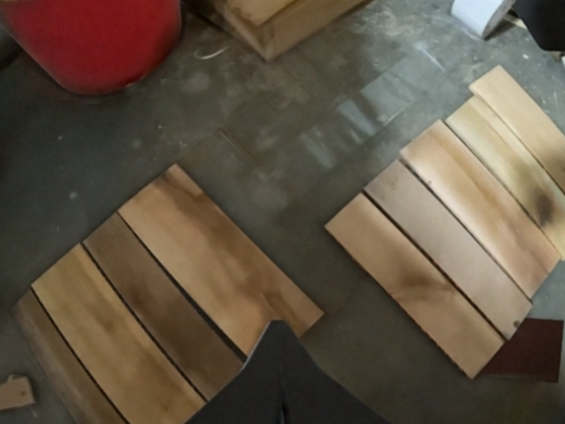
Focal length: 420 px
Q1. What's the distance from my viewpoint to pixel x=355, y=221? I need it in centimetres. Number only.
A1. 42.0

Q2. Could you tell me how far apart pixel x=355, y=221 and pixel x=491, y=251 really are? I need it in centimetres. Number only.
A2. 15.3

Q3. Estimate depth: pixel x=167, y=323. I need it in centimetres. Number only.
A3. 38.7

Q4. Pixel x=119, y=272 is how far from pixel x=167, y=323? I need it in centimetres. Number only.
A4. 7.2

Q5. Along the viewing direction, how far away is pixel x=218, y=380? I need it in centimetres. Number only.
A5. 37.1

